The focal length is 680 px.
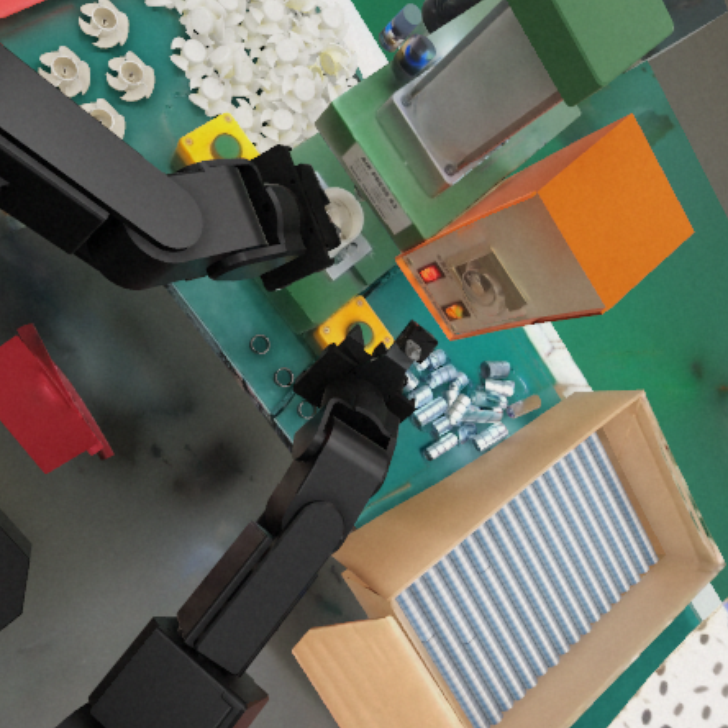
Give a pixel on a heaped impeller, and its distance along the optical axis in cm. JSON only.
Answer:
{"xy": [291, 56], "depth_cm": 75.5}

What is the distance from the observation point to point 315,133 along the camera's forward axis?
791mm

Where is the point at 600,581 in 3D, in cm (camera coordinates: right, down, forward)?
(31.7, 29.1, 88.3)

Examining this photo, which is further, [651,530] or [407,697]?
[651,530]

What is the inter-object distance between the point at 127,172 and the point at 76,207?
1.46 inches

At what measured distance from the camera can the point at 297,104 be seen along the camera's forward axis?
0.77 metres

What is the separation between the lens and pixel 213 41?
0.77m

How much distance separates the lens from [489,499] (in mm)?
735

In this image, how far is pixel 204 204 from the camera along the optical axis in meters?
0.46

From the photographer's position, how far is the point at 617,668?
778 millimetres

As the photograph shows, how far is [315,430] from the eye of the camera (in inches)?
21.90

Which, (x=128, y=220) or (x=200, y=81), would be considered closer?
(x=128, y=220)

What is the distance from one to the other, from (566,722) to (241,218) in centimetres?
64.9

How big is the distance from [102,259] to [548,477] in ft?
2.02

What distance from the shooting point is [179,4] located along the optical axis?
2.500 feet

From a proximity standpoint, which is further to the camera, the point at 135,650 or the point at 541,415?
the point at 541,415

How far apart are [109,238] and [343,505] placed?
0.868ft

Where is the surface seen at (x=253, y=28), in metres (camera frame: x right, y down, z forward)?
(-0.121, -0.365, 0.787)
